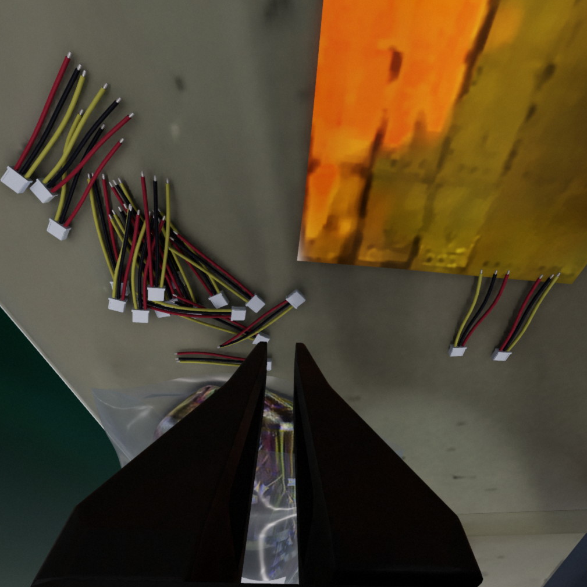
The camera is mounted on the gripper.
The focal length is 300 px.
From the camera's viewpoint, the closer of the spot at pixel (242, 547) and the wired plug seen at (153, 294) is the spot at pixel (242, 547).
The distance from the camera to the spot at pixel (559, 296) is 5 in.
A straight line from the spot at pixel (359, 124) to the wired plug seen at (153, 294) would be 4 in long.
Of the spot at pixel (296, 285) and the spot at pixel (373, 97), the camera is closer to the spot at pixel (373, 97).
The depth of the spot at pixel (320, 66) is 3 in.
The range from the camera to the spot at pixel (367, 447) is 2 in.
Seen from the camera, the spot at pixel (359, 124) lies at a depth of 4 in.
The segment joining the spot at pixel (373, 97) and the spot at pixel (296, 285) has a length of 3 in.
